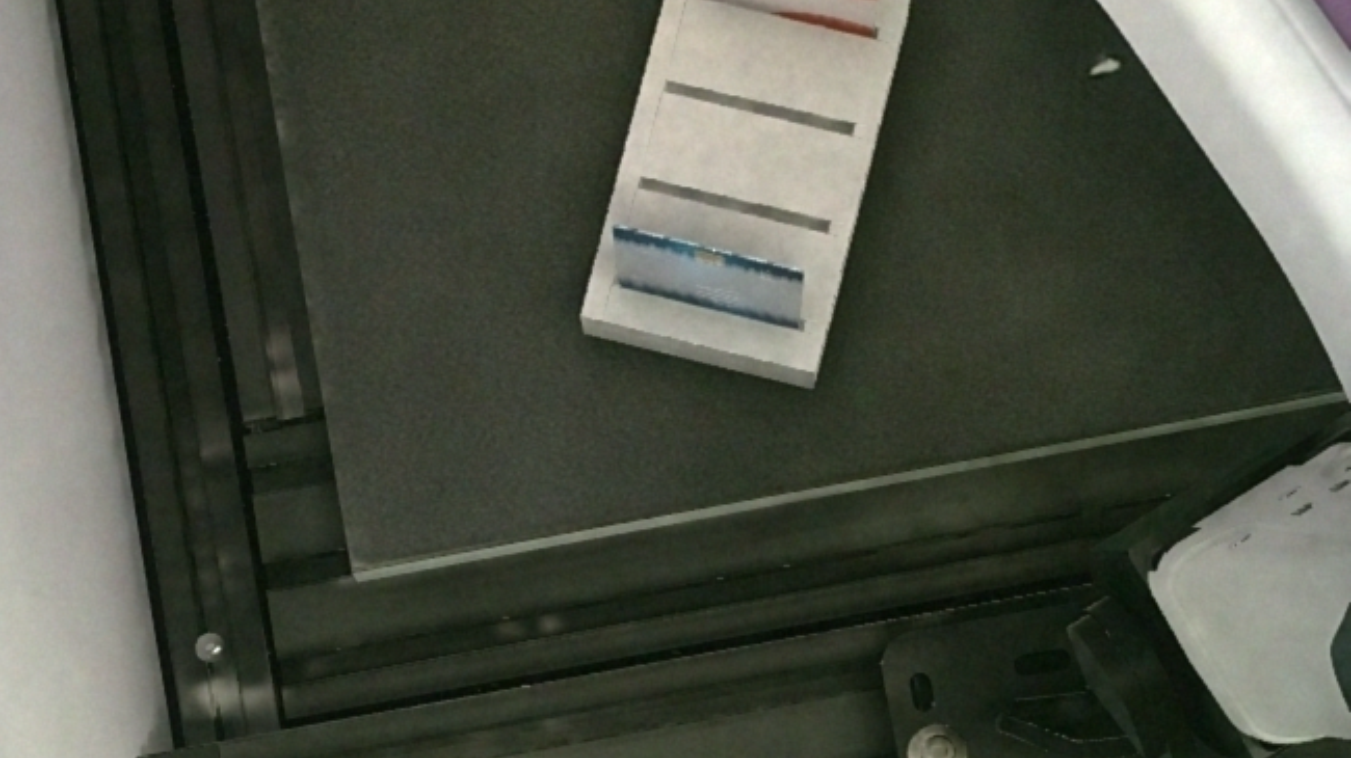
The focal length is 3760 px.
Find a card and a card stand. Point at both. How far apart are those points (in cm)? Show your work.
Card: at (672, 264), depth ≈ 105.1 cm
Card stand: at (770, 121), depth ≈ 109.6 cm
Gap across the image ≈ 5.4 cm
Depth gap = 109.6 − 105.1 = 4.5 cm
Total distance = √(gap across the image² + depth gap²) = √(5.4² + 4.5²) = 7.0 cm
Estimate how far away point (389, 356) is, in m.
1.115
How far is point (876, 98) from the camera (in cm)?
109.6
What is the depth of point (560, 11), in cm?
113.0
